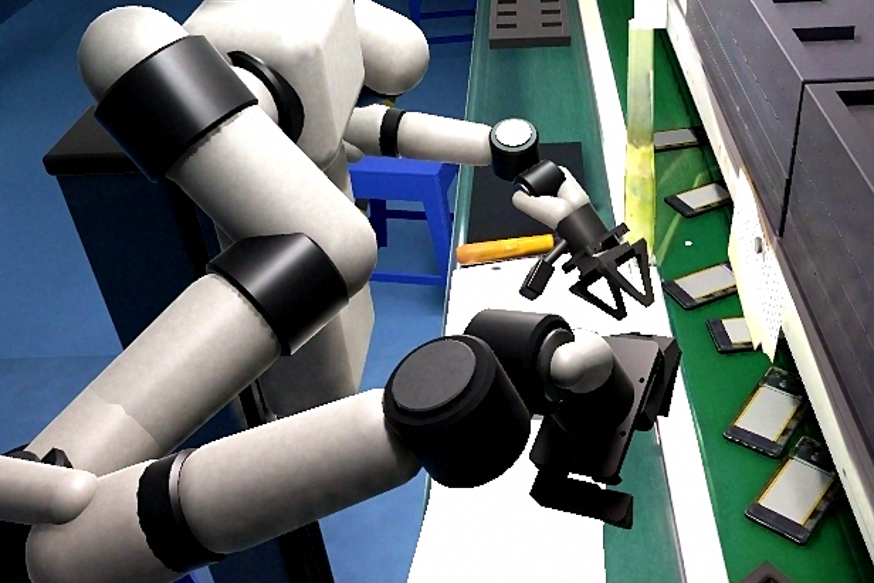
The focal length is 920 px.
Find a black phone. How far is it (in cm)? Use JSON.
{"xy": [776, 396], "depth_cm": 123.4}
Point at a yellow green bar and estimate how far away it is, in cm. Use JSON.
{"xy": [642, 216], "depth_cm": 143.2}
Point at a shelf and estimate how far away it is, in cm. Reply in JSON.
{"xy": [864, 492], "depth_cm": 55.0}
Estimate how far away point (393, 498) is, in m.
2.063
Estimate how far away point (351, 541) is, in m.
1.971
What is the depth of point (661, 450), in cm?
115.5
